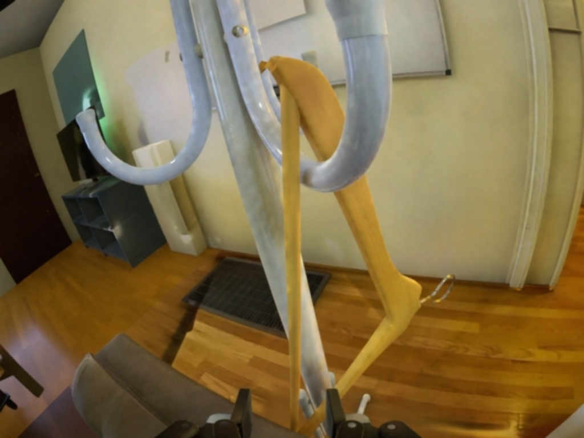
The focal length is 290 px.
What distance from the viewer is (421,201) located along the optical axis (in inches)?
44.86

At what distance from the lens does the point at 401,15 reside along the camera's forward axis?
79.5 cm

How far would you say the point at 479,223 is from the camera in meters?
1.05

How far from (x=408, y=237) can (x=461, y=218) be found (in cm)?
27.1

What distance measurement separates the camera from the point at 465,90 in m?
0.84

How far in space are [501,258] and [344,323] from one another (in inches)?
30.70

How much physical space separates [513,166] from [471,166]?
0.18 meters

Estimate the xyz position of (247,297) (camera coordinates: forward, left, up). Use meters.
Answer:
(1.465, 0.236, -0.416)

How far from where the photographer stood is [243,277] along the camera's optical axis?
1.64 metres

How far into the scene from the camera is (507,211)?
958 mm

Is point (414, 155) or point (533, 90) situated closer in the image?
point (533, 90)

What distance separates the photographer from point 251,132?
0.20m

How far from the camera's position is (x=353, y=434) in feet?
0.34

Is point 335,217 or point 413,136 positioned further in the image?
point 335,217

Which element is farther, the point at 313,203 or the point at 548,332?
the point at 313,203

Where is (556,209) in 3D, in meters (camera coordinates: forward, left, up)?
(0.828, -1.085, 0.039)

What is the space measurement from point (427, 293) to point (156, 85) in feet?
6.27
